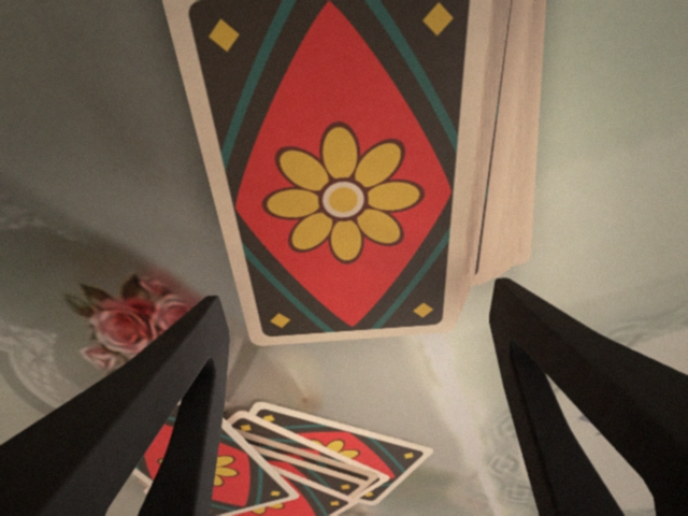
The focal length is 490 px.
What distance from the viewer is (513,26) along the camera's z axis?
0.336 feet

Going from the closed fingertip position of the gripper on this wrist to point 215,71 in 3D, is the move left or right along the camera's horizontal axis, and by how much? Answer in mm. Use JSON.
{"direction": "left", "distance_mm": 26}

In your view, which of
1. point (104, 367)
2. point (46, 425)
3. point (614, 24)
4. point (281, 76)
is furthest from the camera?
point (104, 367)

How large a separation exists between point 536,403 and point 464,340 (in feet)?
0.246

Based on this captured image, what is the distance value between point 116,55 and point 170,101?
0.049ft

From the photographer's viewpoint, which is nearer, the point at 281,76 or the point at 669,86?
the point at 281,76

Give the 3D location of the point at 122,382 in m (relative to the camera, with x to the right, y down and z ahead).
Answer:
(-0.035, 0.020, 0.077)

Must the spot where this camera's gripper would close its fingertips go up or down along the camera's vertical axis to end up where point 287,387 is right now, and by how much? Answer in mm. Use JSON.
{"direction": "down", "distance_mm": 38}

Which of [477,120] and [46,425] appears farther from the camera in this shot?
[477,120]

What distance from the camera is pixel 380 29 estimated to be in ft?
0.273

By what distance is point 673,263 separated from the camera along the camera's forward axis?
0.520 ft

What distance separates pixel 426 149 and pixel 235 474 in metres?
0.172

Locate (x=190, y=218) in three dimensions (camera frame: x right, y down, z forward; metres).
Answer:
(-0.044, -0.011, 0.141)

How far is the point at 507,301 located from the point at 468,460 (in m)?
0.149

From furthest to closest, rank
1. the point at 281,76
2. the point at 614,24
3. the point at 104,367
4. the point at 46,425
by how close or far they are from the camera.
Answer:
the point at 104,367 > the point at 614,24 > the point at 281,76 > the point at 46,425

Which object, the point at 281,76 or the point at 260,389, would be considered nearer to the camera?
the point at 281,76

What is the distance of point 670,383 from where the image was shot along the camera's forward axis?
2.64 inches

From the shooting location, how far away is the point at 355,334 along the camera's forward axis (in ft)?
0.420

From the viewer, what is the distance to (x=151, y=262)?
0.150m

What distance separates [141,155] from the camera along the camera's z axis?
0.128 m

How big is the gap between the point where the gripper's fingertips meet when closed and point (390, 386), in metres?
0.083

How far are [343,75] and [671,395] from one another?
0.071 meters

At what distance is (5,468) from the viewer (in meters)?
0.059

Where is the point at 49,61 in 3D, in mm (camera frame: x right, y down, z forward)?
(-68, -46, 113)

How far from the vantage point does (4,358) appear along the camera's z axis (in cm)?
17.3

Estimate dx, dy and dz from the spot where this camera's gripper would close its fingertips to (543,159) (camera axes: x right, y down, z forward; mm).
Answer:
(51, -39, 15)

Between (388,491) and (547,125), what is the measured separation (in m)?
0.187
